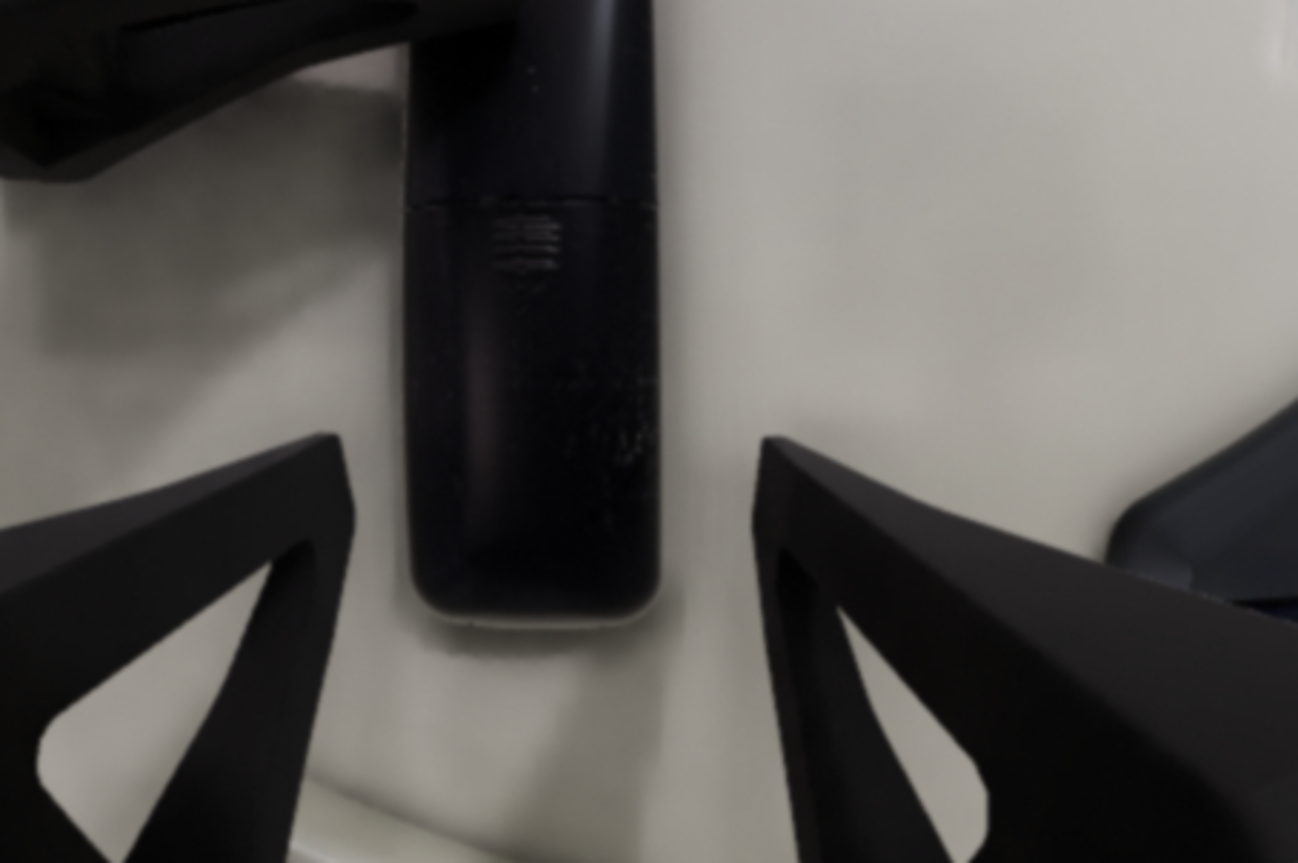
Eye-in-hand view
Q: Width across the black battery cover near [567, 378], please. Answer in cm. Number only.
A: 3.7
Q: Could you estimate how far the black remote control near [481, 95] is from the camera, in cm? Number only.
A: 10.1
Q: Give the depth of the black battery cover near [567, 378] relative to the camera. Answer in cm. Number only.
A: 9.8
